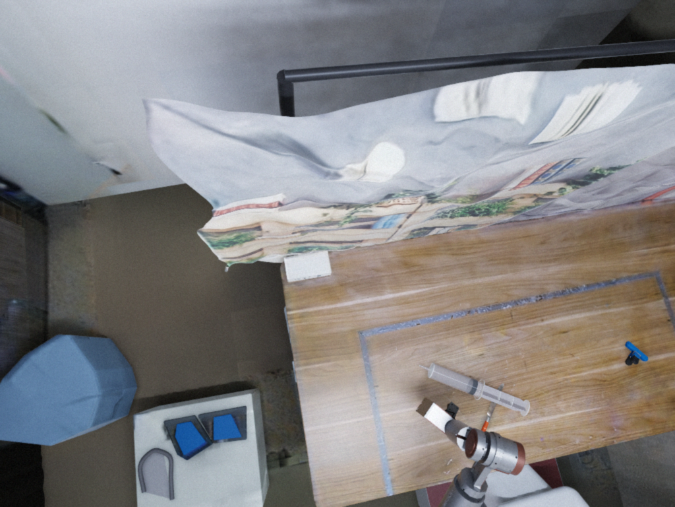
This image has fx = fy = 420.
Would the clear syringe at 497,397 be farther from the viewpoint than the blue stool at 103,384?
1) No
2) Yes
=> 1) No
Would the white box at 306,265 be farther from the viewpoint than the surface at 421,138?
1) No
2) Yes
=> 2) Yes
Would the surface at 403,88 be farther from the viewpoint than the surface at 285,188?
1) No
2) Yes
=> 2) Yes
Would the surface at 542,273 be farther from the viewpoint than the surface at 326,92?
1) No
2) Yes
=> 1) No
